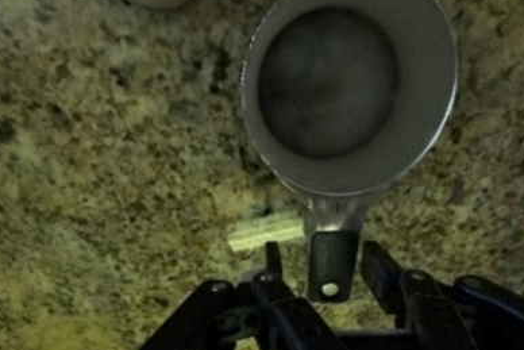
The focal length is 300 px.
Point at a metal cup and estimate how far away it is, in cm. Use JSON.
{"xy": [316, 79], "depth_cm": 15.7}
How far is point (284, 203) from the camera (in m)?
0.188
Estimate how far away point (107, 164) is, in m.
0.174
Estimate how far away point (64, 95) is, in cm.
15.8
